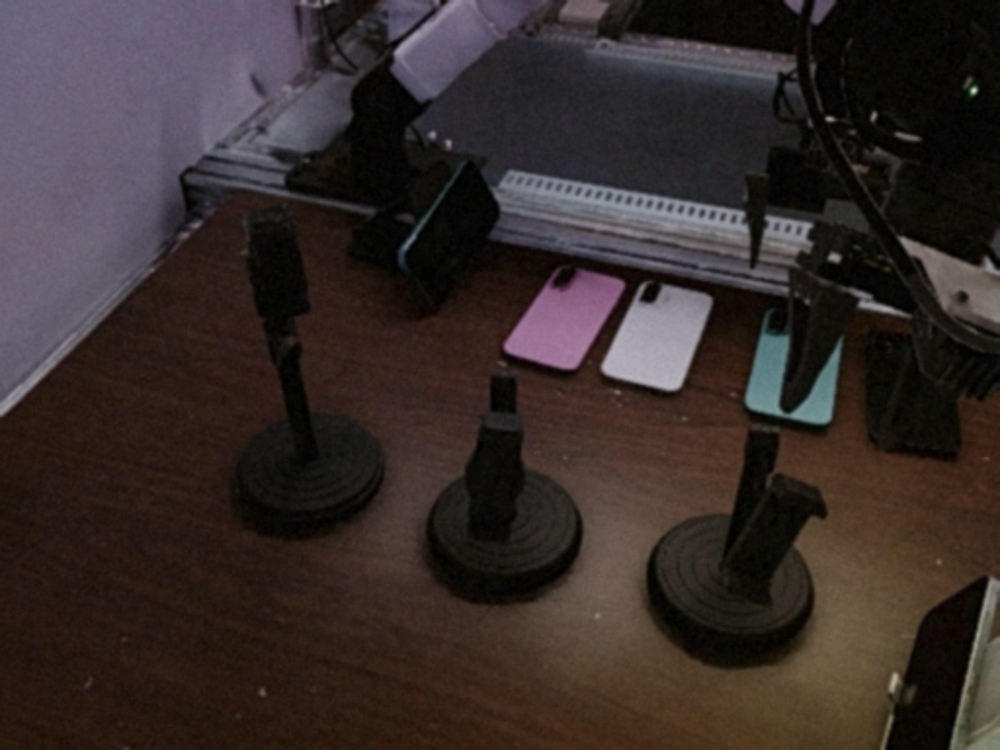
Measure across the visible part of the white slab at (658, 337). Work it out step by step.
True size: about 7.2 cm
Opposite edges: (621, 323), (695, 351)
Apparent size = sqrt((695 - 621)^2 + (351 - 323)^2) = 79 px
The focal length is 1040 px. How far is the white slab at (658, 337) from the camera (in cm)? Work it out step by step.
Depth = focal length * true size / apparent size = 1040 * 7.2 / 79 = 94.8 cm
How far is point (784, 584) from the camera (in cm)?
70.6
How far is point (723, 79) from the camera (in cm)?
133.7
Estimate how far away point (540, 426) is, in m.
0.85
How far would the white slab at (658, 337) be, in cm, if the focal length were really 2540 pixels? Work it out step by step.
Depth = focal length * true size / apparent size = 2540 * 7.2 / 79 = 231.5 cm
